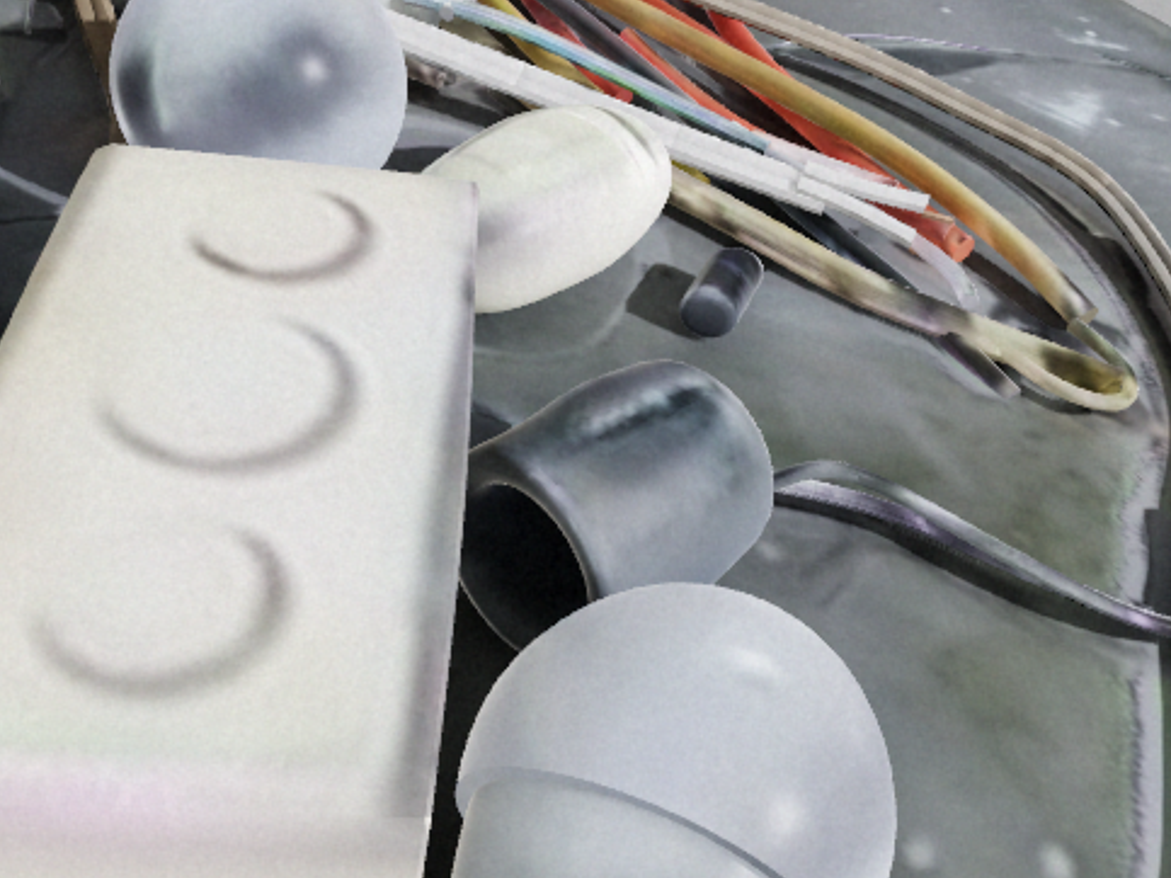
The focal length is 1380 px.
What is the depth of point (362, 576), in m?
0.13
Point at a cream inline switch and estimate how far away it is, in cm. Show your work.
Pixel: (537, 161)
Edges: (525, 111), (588, 277)
Span in the image = sqrt((588 - 525)**2 + (277 - 111)**2) = 178 px
True span ~ 3.4 cm
Depth = focal length * true span / span in the image = 1380 * 3.4 / 178 = 26.4 cm
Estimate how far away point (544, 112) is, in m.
0.27
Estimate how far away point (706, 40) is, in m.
0.34
